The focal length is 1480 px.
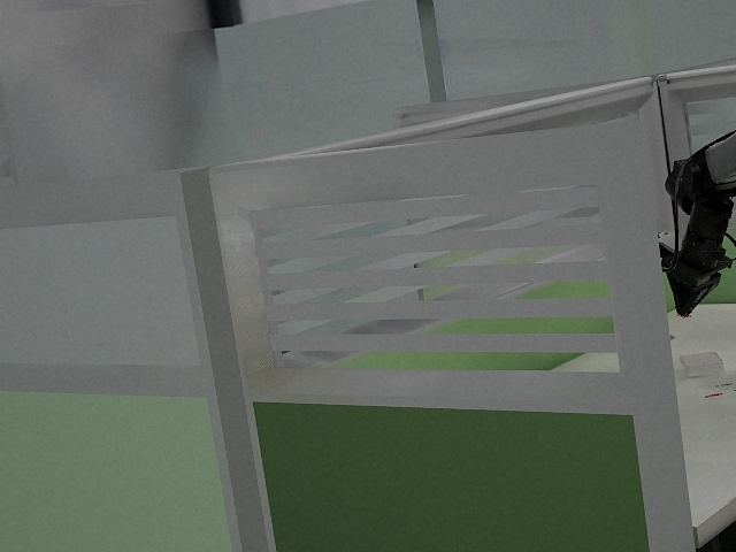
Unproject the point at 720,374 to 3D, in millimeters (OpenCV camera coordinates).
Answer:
(550, 154, 2312)

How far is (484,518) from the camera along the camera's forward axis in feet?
5.687

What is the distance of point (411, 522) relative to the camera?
1.805m

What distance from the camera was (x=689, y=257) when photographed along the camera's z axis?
2.227 metres

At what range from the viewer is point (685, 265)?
223.6 cm

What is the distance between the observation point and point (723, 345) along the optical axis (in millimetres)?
2509

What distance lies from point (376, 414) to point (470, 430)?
0.138 meters

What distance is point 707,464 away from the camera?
6.096 feet

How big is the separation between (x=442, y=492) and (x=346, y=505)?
0.156 metres

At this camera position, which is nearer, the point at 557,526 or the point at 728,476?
the point at 557,526

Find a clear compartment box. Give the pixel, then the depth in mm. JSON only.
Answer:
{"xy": [694, 363], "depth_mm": 2343}

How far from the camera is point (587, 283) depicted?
8.638 ft

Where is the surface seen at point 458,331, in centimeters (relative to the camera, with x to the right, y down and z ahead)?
(14.1, 8.7, 232.1)

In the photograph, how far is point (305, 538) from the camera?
192.3 cm

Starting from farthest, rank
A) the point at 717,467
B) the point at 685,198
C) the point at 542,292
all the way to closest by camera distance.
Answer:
the point at 542,292
the point at 685,198
the point at 717,467

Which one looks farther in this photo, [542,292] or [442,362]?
[542,292]

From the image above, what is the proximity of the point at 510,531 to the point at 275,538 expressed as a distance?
1.244 ft

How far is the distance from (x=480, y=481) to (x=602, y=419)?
0.628 feet
